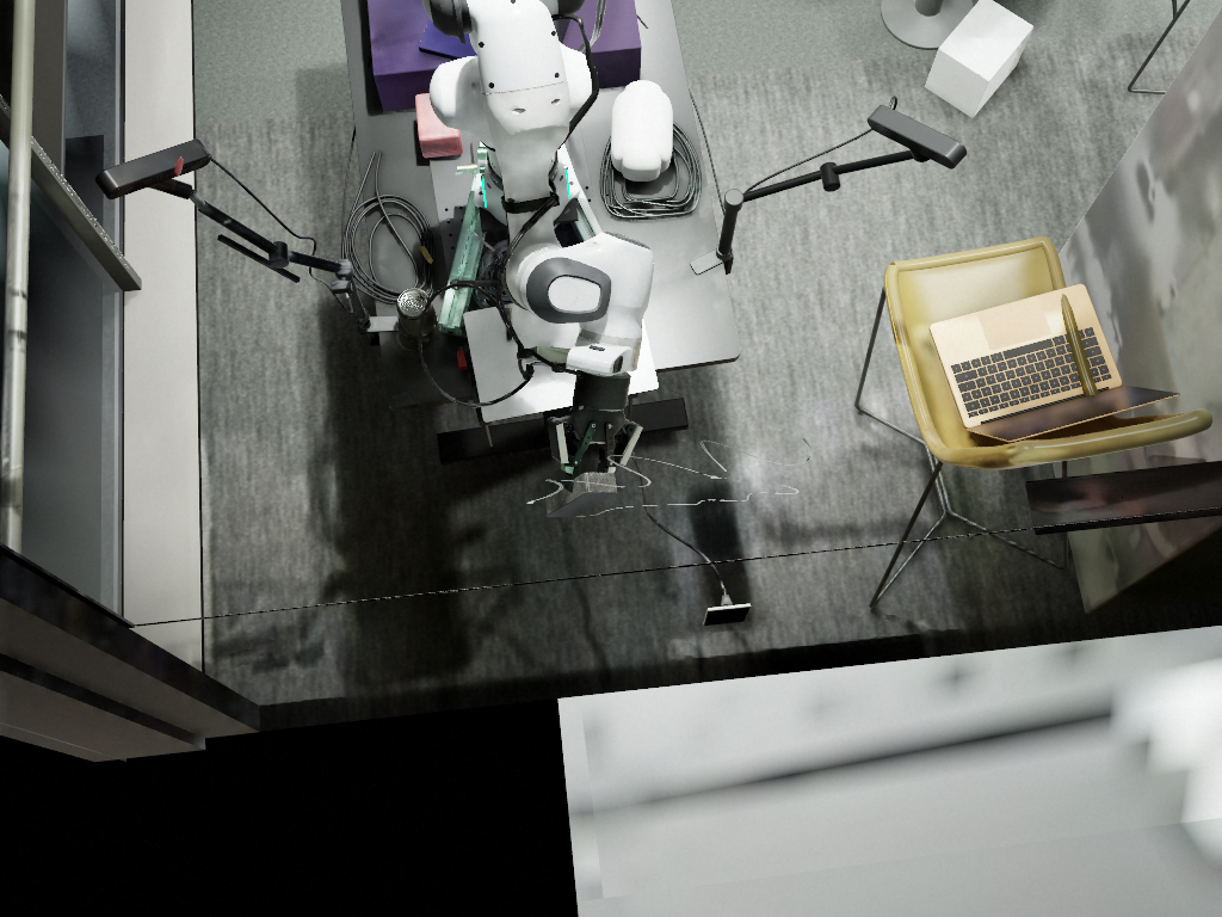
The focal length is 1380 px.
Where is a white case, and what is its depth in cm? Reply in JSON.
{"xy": [639, 122], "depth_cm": 241.8}
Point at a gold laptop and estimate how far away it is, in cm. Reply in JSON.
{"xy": [1031, 354], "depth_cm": 253.4}
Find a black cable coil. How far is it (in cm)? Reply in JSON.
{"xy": [639, 215], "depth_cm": 246.9}
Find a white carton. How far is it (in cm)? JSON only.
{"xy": [979, 74], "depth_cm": 338.9}
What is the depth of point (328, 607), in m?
3.163
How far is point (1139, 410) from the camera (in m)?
2.721
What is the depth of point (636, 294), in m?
1.837
